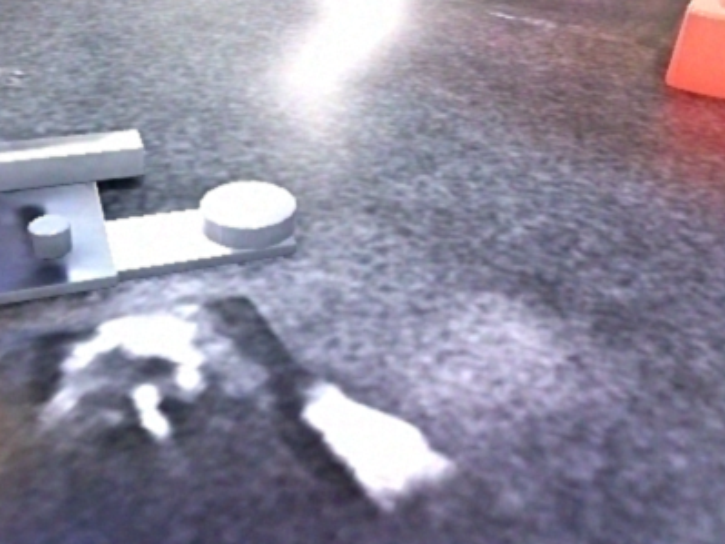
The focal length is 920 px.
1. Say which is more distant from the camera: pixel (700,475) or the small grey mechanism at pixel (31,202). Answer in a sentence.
Between pixel (700,475) and the small grey mechanism at pixel (31,202), the one lying at greater depth is the small grey mechanism at pixel (31,202).
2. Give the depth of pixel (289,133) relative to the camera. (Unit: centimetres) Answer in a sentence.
Pixel (289,133) lies at roughly 31.8cm from the camera.
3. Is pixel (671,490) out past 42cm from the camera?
No.
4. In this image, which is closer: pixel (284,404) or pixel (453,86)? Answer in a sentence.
Of pixel (284,404) and pixel (453,86), the shallower in depth is pixel (284,404).
